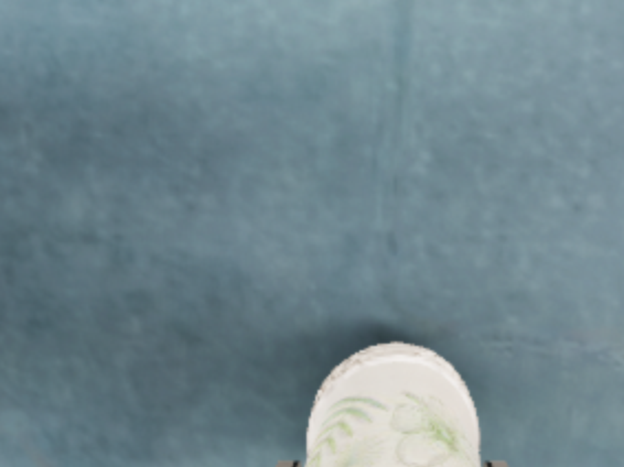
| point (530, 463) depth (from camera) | 9.1 in |
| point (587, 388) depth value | 8.8 in |
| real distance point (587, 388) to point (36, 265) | 10.8 in |
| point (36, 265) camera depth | 10.5 in |
